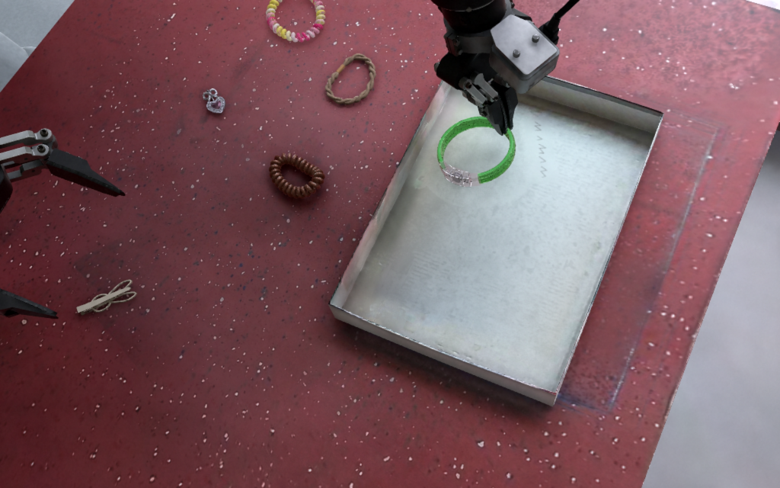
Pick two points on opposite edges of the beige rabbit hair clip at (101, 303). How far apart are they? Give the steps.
Physical size ≈ 5.3 cm
Edges: (81, 315), (130, 288)
Apparent size = √((130 − 81)² + (315 − 288)²) = 56 px
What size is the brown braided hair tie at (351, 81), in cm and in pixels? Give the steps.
Physical size ≈ 6.2 cm
Edges: (334, 102), (371, 60)
Apparent size = √((371 − 334)² + (102 − 60)²) = 56 px
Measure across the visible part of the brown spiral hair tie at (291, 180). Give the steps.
Physical size ≈ 4.0 cm
Edges: (284, 193), (304, 160)
Apparent size = √((304 − 284)² + (193 − 160)²) = 39 px
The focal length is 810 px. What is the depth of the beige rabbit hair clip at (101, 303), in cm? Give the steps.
Distance from the camera = focal length × physical size ÷ apparent size = 810 × 5.3 ÷ 56 = 76.7 cm
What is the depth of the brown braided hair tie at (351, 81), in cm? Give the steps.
Distance from the camera = focal length × physical size ÷ apparent size = 810 × 6.2 ÷ 56 = 89.7 cm
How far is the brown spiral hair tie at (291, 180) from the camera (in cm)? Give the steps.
Distance from the camera = focal length × physical size ÷ apparent size = 810 × 4.0 ÷ 39 = 83.1 cm
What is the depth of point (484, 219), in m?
0.774
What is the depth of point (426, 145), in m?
0.818
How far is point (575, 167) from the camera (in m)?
0.784
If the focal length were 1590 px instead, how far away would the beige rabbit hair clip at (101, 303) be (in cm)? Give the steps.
Distance from the camera = focal length × physical size ÷ apparent size = 1590 × 5.3 ÷ 56 = 150.5 cm
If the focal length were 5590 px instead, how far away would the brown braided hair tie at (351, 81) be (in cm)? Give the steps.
Distance from the camera = focal length × physical size ÷ apparent size = 5590 × 6.2 ÷ 56 = 618.9 cm
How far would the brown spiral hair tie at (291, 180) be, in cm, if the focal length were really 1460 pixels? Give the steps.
Distance from the camera = focal length × physical size ÷ apparent size = 1460 × 4.0 ÷ 39 = 149.7 cm
